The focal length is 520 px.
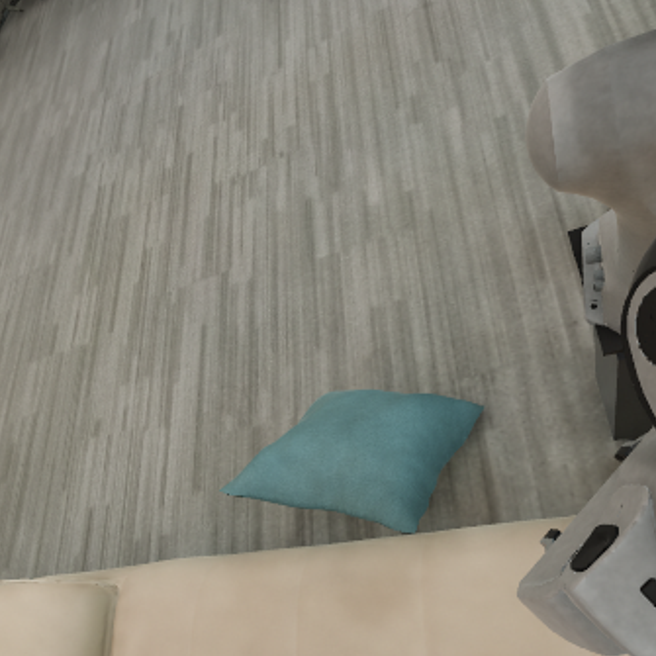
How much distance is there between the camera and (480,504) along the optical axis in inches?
42.16

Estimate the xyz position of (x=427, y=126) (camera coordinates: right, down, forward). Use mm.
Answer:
(296, -591, 1622)

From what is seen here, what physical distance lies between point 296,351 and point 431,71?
98.4 centimetres

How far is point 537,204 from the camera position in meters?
1.335

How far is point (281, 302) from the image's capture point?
1583mm

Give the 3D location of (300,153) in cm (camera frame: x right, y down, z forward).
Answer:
(-9.6, -58.3, 183.8)

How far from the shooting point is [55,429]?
5.937 feet

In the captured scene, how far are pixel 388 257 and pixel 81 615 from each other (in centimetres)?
111.2

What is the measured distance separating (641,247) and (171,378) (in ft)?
4.626

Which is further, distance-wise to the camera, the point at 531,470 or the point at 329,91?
the point at 329,91

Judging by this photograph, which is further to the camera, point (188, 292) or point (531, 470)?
point (188, 292)

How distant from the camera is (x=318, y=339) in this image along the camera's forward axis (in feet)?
4.782

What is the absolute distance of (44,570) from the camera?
5.069ft

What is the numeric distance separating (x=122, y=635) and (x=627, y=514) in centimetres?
91.1

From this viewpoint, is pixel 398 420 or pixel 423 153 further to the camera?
pixel 423 153

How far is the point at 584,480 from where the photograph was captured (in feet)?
3.303

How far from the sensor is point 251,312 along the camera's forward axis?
5.317 ft

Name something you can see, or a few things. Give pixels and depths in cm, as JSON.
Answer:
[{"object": "blue cushion", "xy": [373, 453], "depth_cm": 95.2}]
